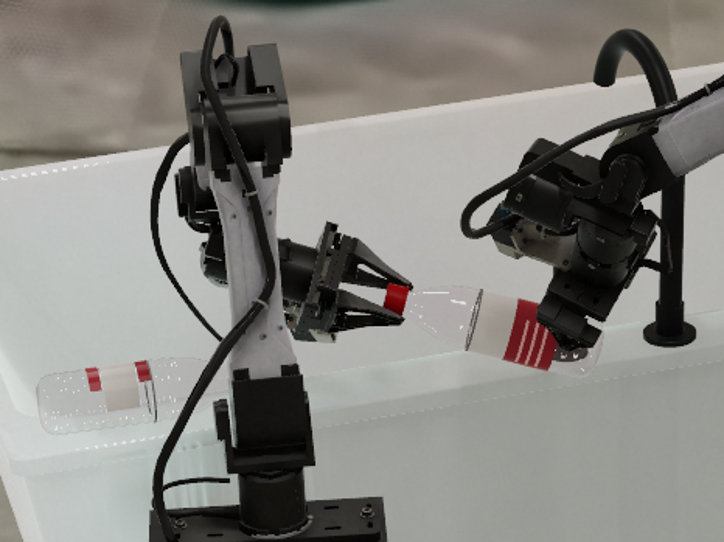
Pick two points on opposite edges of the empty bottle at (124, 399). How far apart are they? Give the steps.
True size ≈ 6.2 cm
Endpoints: (119, 363), (128, 425)
Apparent size = √((128 − 119)² + (425 − 363)²) = 63 px
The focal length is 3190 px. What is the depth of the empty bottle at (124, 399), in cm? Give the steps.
Depth = focal length × true size ÷ apparent size = 3190 × 6.2 ÷ 63 = 313.9 cm
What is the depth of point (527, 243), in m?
3.08
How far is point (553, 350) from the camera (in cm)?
316.8
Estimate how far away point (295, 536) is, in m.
2.97
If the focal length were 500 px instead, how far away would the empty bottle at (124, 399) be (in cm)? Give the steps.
Depth = focal length × true size ÷ apparent size = 500 × 6.2 ÷ 63 = 49.2 cm
